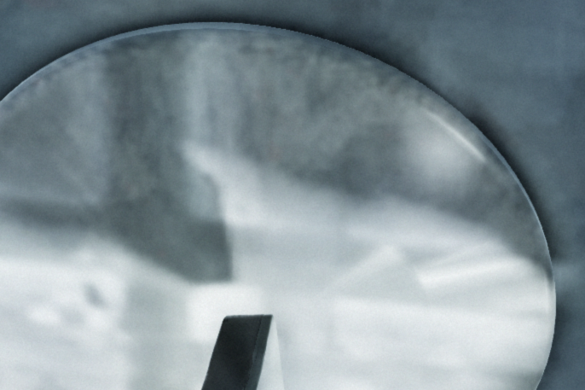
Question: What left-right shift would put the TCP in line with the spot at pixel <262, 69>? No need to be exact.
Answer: 3 cm left

